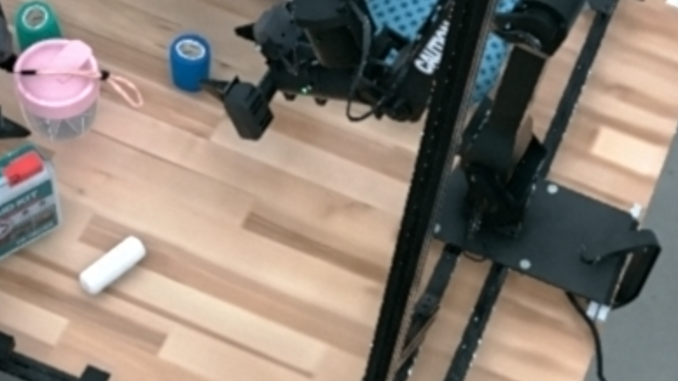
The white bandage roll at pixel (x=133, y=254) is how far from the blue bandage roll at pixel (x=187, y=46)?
Straight line: 26 cm.
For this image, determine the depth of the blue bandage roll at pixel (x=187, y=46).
Close to 182 cm.
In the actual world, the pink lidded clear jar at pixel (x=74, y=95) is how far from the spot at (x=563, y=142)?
roughly 56 cm
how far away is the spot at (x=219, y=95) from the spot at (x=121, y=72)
The distance is about 16 cm.
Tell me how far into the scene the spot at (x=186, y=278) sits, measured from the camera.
Somewhere near 172 cm.
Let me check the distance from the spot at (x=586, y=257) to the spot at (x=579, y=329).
It comes to 8 cm.
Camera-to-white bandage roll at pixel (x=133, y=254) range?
Roughly 170 cm.
